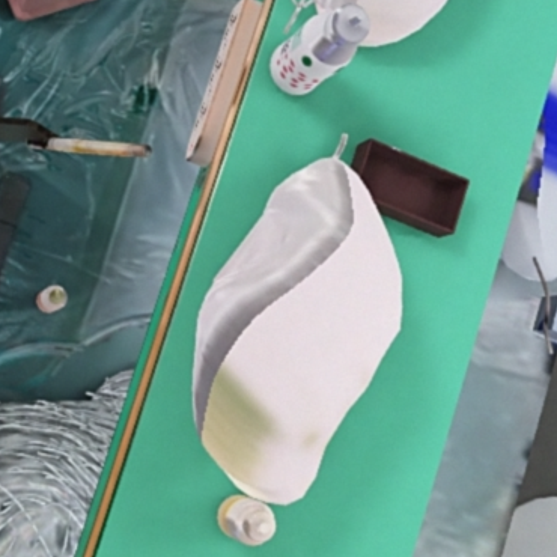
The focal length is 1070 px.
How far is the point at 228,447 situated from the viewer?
3.068 feet

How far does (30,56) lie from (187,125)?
24.8 cm

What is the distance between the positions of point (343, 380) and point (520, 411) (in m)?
0.89

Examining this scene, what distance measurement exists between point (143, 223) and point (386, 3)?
62.5cm

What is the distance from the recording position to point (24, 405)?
4.802ft

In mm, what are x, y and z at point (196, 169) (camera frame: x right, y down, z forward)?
(-124, -164, 1622)

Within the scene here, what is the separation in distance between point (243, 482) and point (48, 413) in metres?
0.60

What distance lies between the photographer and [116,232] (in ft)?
5.16

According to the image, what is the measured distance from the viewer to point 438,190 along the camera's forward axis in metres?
1.14

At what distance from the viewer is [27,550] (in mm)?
1431

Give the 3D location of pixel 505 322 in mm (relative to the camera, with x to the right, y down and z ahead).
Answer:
(374, 74, 1773)

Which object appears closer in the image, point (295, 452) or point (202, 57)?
point (295, 452)

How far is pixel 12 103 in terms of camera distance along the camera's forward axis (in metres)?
1.54

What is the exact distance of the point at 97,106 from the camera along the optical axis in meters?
1.58

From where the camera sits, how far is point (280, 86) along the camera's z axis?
1.09 metres

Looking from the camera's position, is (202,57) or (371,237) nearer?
(371,237)

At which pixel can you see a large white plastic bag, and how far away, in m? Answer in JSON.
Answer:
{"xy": [295, 380], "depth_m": 0.937}
